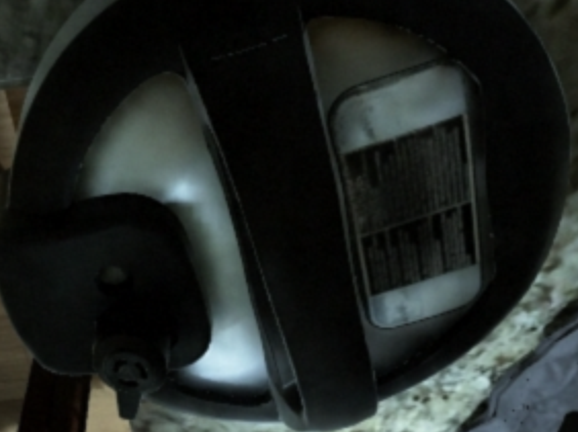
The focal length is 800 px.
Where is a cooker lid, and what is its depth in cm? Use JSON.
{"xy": [382, 134], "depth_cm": 28.1}
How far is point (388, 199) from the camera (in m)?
0.297
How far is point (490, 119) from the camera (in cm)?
28.1
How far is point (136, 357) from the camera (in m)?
0.293
